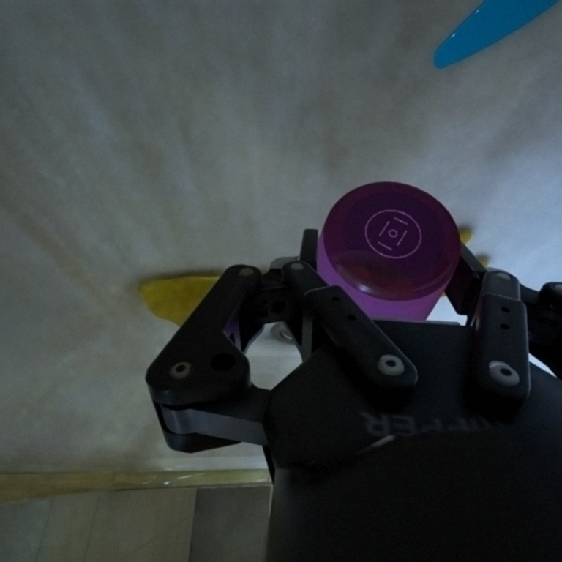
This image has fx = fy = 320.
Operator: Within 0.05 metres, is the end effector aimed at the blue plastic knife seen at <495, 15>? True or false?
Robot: False
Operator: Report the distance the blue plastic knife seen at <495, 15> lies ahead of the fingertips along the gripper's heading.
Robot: Roughly 0.009 metres
